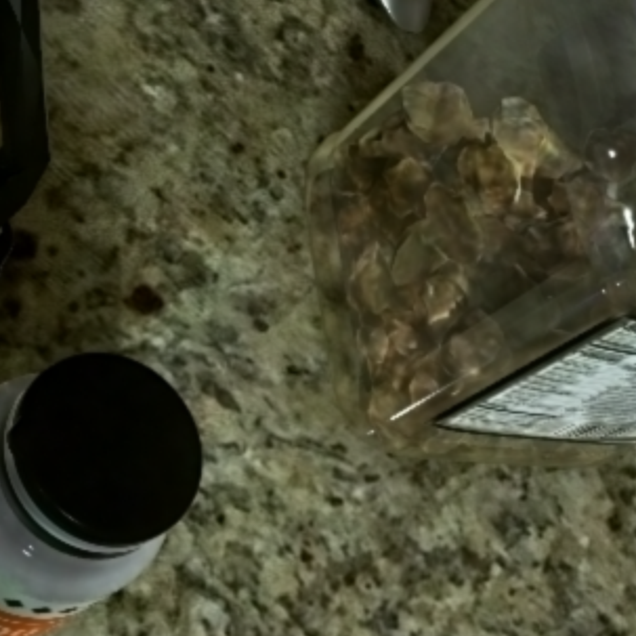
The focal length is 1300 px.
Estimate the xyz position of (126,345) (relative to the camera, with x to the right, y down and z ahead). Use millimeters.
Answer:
(-58, 8, 392)

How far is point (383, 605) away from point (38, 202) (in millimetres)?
164

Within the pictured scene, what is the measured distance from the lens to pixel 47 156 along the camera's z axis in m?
0.121

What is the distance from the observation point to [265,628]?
1.238 feet

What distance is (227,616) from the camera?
1.221 ft

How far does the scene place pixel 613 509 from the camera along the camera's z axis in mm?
478

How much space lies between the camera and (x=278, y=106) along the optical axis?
0.468m

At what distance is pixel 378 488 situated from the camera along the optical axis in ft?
1.385

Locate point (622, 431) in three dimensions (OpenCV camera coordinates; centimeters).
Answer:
(9.9, 3.7, 42.9)

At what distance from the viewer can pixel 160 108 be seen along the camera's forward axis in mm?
438

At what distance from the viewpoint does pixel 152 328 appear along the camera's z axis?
399 mm

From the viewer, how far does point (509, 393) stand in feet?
1.249

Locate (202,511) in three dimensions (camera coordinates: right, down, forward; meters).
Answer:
(-0.034, 0.057, 0.382)
